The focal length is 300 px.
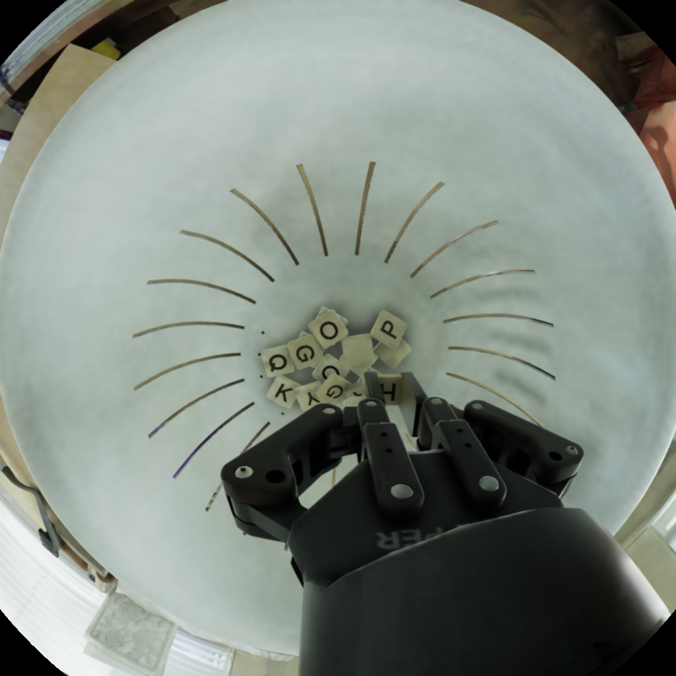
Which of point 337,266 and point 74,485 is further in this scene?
point 337,266

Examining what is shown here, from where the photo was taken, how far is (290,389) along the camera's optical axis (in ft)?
0.65

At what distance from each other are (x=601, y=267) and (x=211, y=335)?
199 millimetres

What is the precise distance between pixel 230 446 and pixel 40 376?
13.9 cm

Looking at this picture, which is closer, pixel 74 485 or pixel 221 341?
pixel 74 485

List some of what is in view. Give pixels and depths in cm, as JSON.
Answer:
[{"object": "blank tile", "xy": [352, 352], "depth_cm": 18.7}]

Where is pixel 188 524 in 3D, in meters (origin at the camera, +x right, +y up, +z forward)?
(-0.083, -0.103, 0.129)

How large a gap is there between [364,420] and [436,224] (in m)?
0.10

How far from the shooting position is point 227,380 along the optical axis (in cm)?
19.3

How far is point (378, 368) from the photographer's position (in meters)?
0.20

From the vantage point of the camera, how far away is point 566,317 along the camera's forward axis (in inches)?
4.00

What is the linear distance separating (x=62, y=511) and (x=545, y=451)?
0.19 meters

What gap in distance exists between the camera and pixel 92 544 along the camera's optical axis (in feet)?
0.25

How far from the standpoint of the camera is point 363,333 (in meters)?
0.19

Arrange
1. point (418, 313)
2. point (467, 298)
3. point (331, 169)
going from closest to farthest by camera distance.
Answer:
point (331, 169)
point (467, 298)
point (418, 313)

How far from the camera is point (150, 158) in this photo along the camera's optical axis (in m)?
0.06

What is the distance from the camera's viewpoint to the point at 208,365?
18.1 centimetres

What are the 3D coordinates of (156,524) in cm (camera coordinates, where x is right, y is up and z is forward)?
(-9.3, -9.6, 11.2)
